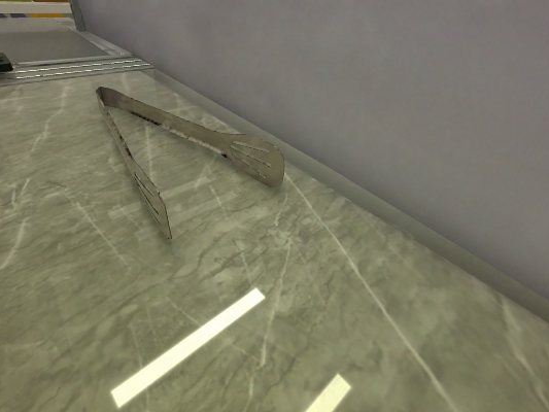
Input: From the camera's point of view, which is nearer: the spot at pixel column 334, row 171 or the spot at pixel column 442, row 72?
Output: the spot at pixel column 442, row 72
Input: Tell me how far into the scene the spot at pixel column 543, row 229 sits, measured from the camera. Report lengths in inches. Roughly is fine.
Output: 8 in
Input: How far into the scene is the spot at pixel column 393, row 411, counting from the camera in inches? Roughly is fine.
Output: 6 in
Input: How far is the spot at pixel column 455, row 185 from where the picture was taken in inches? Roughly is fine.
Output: 9 in
